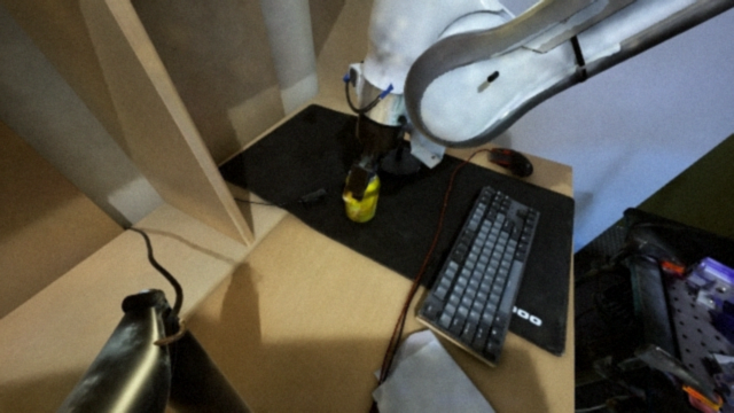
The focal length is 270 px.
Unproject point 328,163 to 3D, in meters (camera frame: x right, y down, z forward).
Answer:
(-0.099, -0.110, 0.680)

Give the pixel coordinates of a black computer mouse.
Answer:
(515, 161)

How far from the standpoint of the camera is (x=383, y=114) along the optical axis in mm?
351

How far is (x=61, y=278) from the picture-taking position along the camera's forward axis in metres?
0.466

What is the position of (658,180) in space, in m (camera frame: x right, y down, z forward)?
(1.065, -0.094, 0.967)

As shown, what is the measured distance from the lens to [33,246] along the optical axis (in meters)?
0.422

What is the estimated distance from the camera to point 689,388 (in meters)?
0.406

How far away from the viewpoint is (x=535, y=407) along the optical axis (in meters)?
0.378

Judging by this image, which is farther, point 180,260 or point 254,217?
point 254,217

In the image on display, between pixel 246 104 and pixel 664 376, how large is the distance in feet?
3.254

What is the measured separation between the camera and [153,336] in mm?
173

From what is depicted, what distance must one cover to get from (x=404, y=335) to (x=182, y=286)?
389mm

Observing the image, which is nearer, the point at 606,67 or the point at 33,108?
the point at 606,67

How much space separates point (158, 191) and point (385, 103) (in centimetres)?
51.0

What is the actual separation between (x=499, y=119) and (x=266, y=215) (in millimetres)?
486

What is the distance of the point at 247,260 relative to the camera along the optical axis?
517mm

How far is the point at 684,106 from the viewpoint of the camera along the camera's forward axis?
31.91 inches

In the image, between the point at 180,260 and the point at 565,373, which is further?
the point at 180,260
